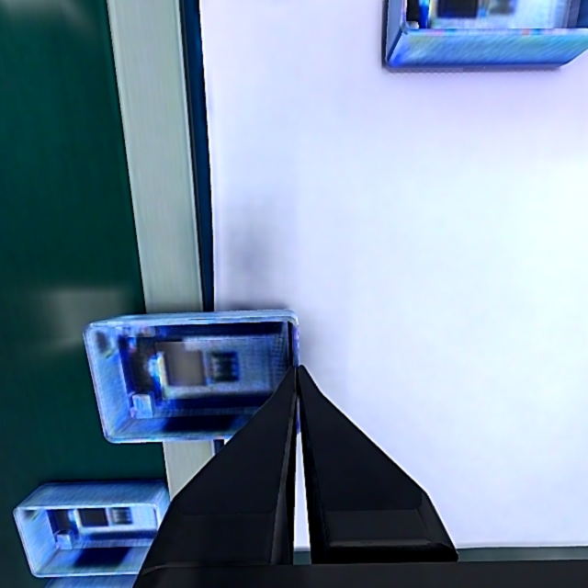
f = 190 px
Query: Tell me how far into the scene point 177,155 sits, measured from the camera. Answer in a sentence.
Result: The distance from the camera to point 177,155 is 11.9 centimetres.
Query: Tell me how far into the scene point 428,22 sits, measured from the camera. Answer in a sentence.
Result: The distance from the camera to point 428,22 is 10.9 centimetres.
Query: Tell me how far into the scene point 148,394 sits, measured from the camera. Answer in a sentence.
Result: The distance from the camera to point 148,394 is 11.9 centimetres.
